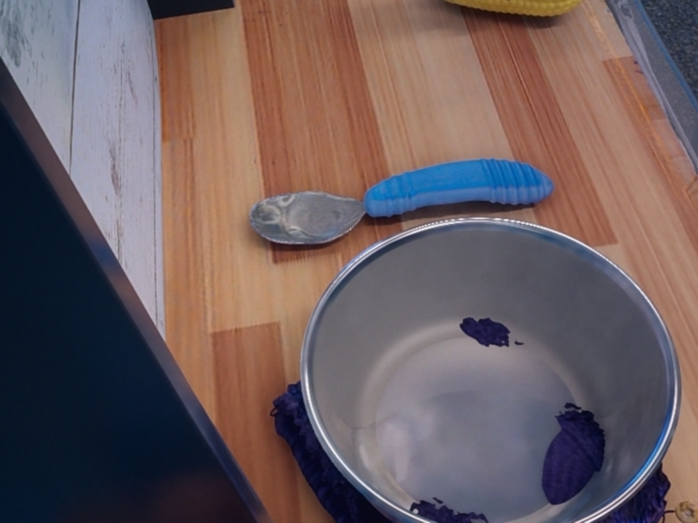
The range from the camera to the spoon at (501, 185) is 387 millimeters.
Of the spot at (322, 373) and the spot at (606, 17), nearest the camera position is the spot at (322, 373).
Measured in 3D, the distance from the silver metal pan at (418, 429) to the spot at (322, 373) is 44 millimeters.
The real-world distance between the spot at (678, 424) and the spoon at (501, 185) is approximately 122 millimeters.
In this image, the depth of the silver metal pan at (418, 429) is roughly 320 millimeters.
